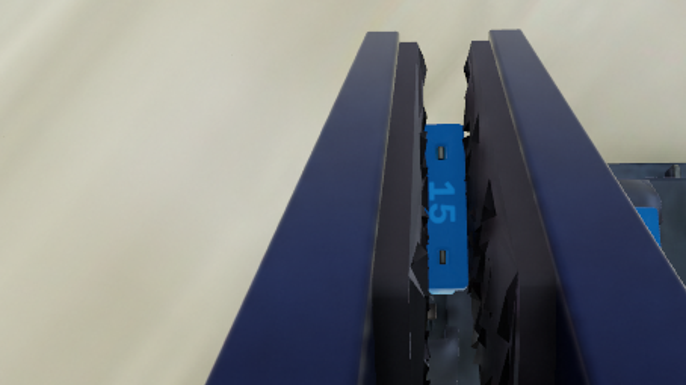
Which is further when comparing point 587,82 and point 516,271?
point 587,82

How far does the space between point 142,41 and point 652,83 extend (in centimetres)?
10.7

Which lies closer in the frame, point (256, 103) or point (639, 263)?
point (639, 263)

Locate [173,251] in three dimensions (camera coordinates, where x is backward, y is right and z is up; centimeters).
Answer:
(-16.0, -3.3, -1.2)

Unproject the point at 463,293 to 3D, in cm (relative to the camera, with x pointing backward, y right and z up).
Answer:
(-12.4, 1.9, -1.6)

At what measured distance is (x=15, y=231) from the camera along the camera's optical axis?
164 millimetres

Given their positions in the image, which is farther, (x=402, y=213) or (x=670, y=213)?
(x=670, y=213)

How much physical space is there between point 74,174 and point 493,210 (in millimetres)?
128

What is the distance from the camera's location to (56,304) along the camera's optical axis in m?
0.159

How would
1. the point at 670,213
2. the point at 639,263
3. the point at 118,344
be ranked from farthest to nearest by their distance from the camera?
1. the point at 118,344
2. the point at 670,213
3. the point at 639,263

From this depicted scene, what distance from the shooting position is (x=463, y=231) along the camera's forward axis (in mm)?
86

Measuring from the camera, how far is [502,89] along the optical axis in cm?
7.0

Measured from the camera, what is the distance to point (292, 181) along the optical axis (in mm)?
161

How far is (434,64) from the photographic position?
0.164 metres

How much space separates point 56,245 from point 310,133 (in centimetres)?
5.4

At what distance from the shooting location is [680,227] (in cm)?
12.3

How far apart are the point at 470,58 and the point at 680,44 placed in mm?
97

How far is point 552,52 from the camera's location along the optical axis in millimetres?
163

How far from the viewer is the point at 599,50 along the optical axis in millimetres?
162

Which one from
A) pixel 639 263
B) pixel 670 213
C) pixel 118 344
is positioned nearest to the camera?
pixel 639 263

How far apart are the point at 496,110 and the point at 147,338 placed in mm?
109

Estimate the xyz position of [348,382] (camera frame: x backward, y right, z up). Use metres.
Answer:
(-0.034, 0.000, -0.008)

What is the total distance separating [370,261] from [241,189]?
0.120 m
